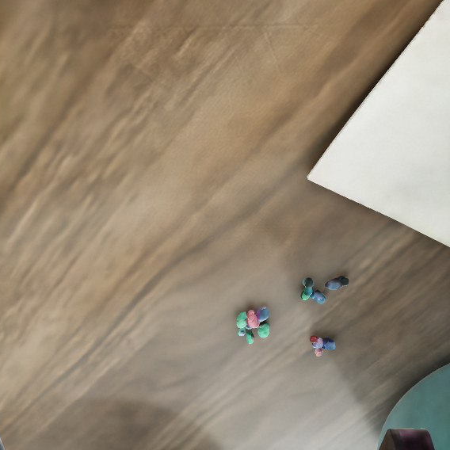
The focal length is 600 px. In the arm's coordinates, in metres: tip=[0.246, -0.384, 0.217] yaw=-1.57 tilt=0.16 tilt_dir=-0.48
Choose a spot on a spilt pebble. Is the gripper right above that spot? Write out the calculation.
Spilt pebble: pixel (265, 329)
Spot straight below the gripper: (167, 126)
Offset right in the picture ≈ 0.043 m
Offset up in the picture ≈ -0.105 m
Picture right, in the arm's axes = (cos(yaw), sin(yaw)) = (cos(-1.57), sin(-1.57)) = (0.001, -1.000)
Picture up, in the arm's axes = (-sin(yaw), cos(yaw)) = (1.000, 0.001)
Move = offset right × picture right + offset up × picture up = 0.043 × (0.001, -1.000) + (-0.105) × (1.000, 0.001) = (-0.105, -0.043) m
Goal = tip + move = (0.246, -0.384) + (-0.105, -0.043) = (0.141, -0.427) m
Distance to move = √((-0.105)² + (-0.043)²) = 0.113 m
Lined up (within 0.02 m)? 0.113 ≥ 0.02, so no
